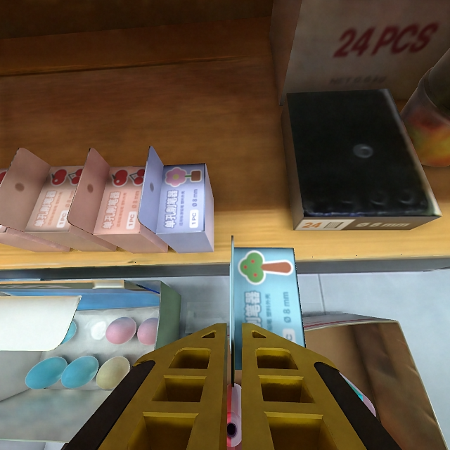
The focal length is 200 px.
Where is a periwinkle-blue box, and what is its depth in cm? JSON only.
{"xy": [168, 194], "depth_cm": 14.1}
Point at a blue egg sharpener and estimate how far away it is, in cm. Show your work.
Location: (41, 370)
Edges: (39, 362), (53, 384)
Apparent size = √((53 − 39)² + (384 − 362)²) = 26 px
Actual size ≈ 3.1 cm
Distance = focal length × actual size ÷ apparent size = 200 × 3.1 ÷ 26 = 23.8 cm
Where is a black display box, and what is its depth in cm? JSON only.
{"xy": [385, 184], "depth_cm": 16.3}
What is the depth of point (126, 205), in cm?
14.0
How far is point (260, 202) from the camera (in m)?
0.20
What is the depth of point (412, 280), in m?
0.28
